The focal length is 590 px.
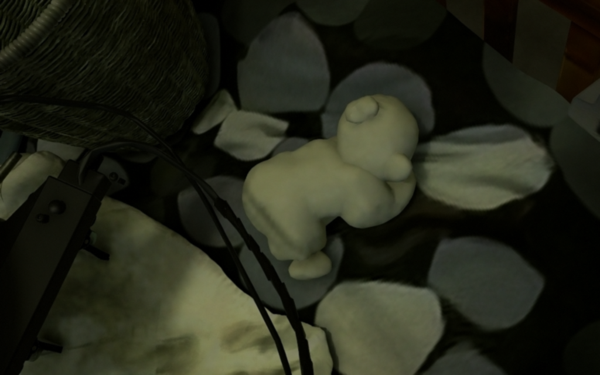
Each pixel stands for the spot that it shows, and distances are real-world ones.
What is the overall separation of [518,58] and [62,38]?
125.5cm

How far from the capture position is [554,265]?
19.64 inches

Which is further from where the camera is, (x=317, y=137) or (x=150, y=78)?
(x=317, y=137)

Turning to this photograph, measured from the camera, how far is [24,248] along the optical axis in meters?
0.398

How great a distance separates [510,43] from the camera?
61.7 centimetres

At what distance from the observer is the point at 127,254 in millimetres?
578

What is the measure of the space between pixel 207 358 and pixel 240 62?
0.304 meters

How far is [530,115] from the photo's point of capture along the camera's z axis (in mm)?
514

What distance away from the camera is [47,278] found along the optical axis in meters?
0.392

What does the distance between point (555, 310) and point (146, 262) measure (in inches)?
14.51

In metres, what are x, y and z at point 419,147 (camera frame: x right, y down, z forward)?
(0.110, -0.036, 0.544)

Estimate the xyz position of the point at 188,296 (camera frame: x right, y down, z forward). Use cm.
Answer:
(-10.3, 10.1, 54.6)

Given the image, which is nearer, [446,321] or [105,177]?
[105,177]

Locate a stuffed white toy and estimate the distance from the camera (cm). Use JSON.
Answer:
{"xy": [371, 138], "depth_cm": 47.7}

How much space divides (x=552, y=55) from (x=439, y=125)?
104.3 centimetres

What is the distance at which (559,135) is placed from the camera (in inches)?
20.07

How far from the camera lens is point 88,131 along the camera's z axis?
1.825ft

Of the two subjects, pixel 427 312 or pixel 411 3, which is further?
pixel 411 3
